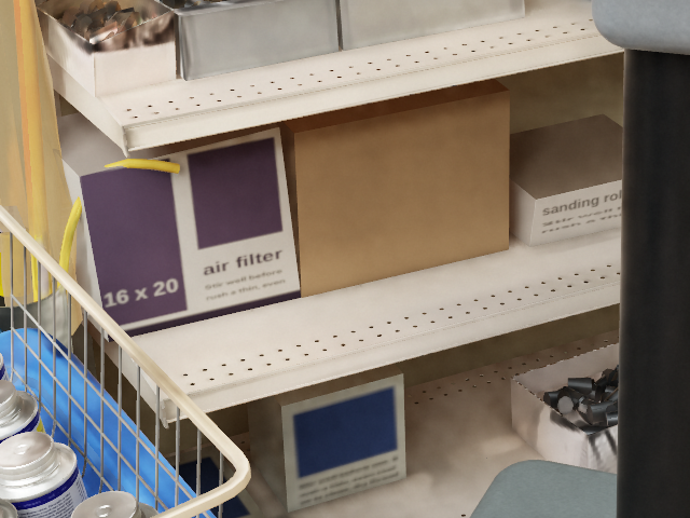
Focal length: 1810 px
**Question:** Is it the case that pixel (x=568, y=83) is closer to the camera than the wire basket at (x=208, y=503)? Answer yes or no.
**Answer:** no

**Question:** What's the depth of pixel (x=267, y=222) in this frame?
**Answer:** approx. 2.38 metres

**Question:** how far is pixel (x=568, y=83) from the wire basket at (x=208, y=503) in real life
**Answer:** approx. 1.82 metres

